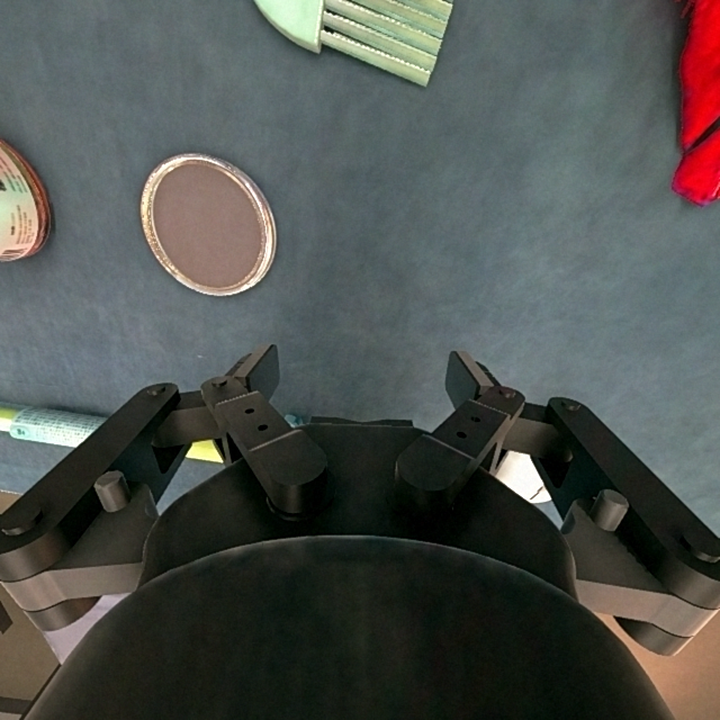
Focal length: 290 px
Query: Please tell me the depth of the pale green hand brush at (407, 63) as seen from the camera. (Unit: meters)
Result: 0.155 m
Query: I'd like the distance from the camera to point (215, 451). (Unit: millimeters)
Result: 253 mm
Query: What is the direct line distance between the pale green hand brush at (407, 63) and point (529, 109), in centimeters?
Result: 7.2 cm
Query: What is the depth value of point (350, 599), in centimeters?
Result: 2.3 cm
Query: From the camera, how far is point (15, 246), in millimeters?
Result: 185 mm
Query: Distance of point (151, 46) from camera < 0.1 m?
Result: No
